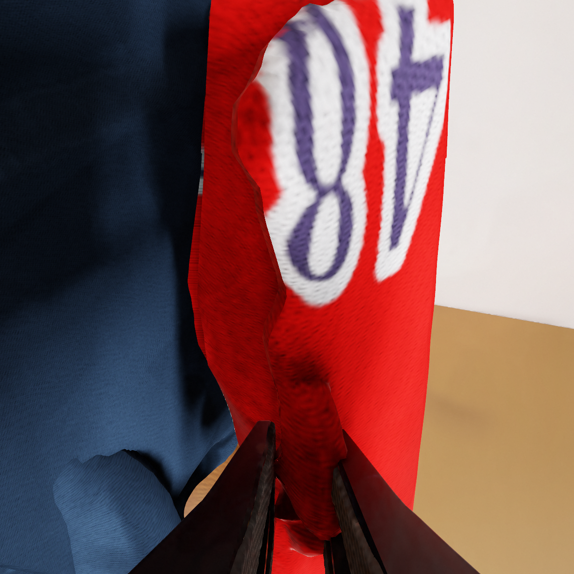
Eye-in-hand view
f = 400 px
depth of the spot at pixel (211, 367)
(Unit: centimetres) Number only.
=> 13.6
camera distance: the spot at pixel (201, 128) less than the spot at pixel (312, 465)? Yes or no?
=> no
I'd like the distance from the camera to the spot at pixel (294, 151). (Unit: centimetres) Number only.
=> 5.7
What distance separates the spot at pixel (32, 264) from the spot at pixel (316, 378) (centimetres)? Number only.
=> 10.5
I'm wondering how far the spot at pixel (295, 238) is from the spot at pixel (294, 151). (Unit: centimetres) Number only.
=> 1.4
